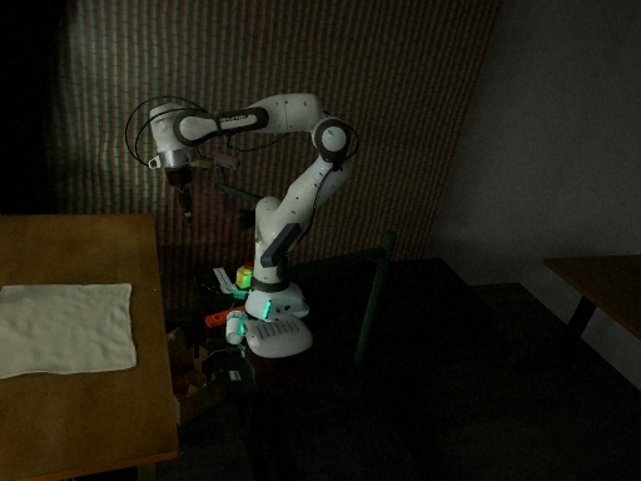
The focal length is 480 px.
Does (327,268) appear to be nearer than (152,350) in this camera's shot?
Yes

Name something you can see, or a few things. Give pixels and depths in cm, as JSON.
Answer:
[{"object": "cloth towel", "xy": [71, 313], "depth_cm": 144.0}]

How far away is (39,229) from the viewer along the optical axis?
1.806 metres

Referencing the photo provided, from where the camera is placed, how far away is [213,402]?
2.266 meters

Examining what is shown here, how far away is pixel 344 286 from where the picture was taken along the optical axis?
1.965 m

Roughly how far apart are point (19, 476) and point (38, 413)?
163 millimetres

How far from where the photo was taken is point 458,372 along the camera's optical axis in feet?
9.078

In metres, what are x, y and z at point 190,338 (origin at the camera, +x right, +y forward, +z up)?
(-0.719, 2.647, -0.545)

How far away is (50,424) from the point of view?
1114 mm

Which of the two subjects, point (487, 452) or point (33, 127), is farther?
point (487, 452)

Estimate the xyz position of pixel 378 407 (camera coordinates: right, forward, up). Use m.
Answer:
(0.298, 2.439, -0.855)

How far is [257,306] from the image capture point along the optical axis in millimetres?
1610

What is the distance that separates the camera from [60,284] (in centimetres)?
154.6

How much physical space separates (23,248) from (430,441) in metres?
1.943

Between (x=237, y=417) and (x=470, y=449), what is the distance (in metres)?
1.130

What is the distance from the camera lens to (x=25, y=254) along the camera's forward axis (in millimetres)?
1659

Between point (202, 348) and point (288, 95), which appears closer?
point (288, 95)

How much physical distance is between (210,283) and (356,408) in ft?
3.522
